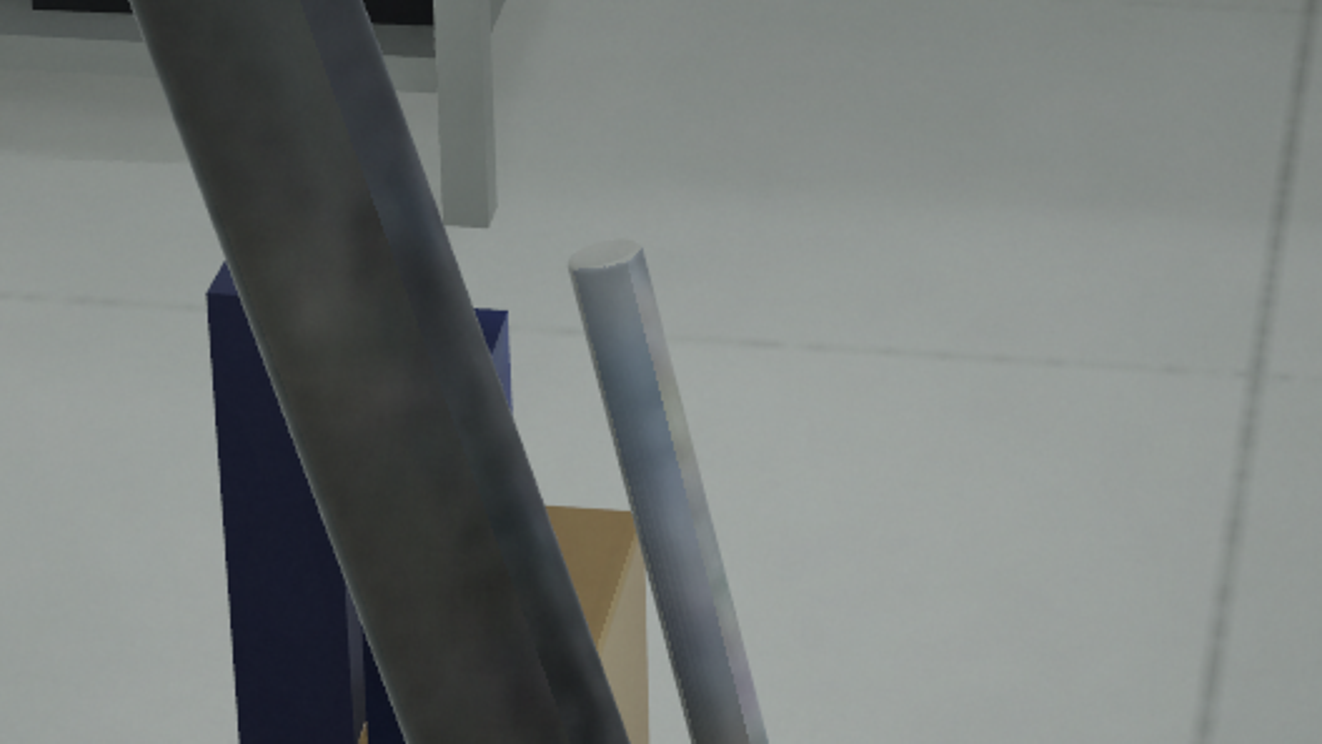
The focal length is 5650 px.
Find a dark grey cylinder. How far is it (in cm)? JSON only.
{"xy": [309, 171], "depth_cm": 154.2}
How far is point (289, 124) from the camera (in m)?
1.538
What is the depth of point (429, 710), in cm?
159.1
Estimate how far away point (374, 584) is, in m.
1.583
